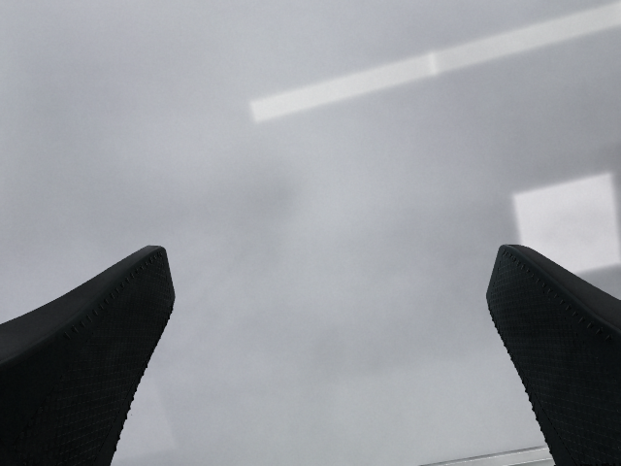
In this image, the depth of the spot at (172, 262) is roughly 242mm.
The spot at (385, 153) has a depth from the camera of 223mm.
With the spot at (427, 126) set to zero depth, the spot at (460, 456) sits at 36mm.
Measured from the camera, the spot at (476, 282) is 234mm away.
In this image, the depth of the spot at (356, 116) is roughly 220mm.
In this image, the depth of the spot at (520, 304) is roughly 104mm.
